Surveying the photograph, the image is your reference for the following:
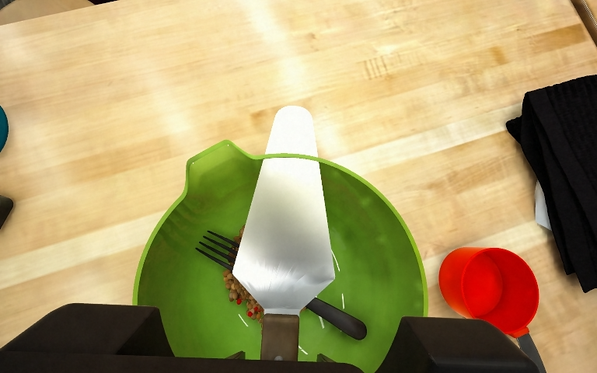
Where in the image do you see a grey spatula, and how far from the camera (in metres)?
(289,266), 0.139 metres

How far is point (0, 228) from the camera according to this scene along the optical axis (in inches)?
8.95

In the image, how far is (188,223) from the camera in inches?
7.12

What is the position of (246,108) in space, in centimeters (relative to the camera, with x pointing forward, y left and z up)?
(26.2, 5.9, 8.9)

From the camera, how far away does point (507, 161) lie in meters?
0.27

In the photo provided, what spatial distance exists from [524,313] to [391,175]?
17.3 cm

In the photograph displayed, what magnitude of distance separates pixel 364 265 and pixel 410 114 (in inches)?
7.15

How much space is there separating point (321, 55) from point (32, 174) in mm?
337

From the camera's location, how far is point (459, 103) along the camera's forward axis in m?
0.28

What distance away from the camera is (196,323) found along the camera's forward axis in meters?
0.19

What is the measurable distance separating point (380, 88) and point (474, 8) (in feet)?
0.57

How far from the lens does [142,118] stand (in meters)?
0.25

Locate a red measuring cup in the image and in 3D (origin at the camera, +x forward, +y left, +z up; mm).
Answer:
(497, 287), at (242, -208, -105)

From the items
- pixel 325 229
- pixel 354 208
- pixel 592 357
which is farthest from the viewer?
pixel 592 357

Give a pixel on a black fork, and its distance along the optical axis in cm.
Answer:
(320, 308), 19.4 cm

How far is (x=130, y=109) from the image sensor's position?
10.03 inches

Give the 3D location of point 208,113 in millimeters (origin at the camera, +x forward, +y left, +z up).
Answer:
(259, 100, 81)

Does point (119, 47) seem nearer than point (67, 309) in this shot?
No

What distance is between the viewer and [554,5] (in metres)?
0.31

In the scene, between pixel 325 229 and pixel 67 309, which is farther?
pixel 325 229
